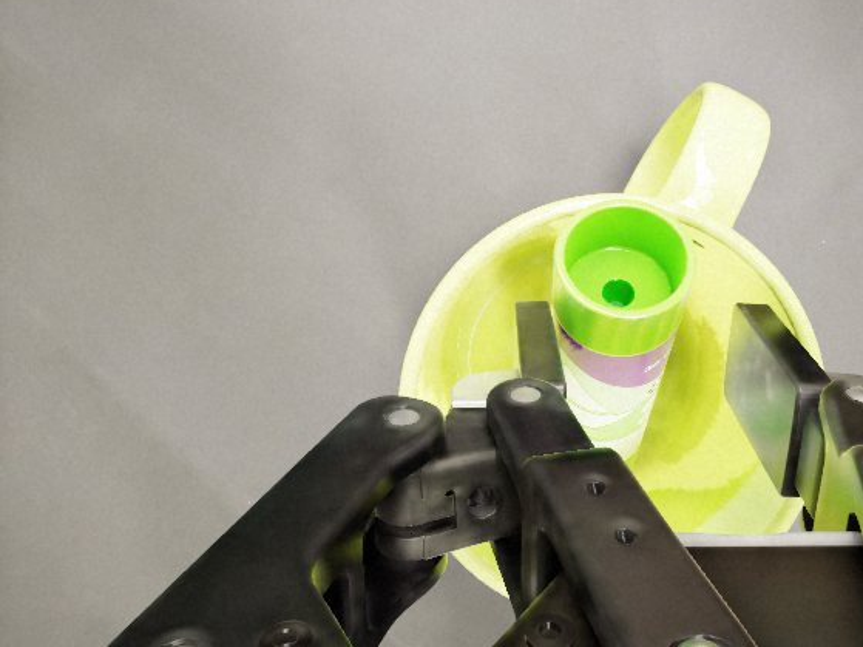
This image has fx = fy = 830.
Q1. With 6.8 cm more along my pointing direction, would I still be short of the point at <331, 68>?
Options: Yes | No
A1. Yes

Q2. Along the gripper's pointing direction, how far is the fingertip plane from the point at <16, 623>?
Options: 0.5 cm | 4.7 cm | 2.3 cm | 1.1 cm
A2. 4.7 cm

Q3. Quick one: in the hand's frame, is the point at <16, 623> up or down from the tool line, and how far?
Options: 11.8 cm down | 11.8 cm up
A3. 11.8 cm down

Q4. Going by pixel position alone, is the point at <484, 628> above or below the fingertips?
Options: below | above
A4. below

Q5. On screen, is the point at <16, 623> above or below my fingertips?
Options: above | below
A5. below

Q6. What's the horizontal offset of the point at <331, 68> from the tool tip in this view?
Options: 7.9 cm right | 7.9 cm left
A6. 7.9 cm left

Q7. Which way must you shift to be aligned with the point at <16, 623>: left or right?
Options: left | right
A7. left

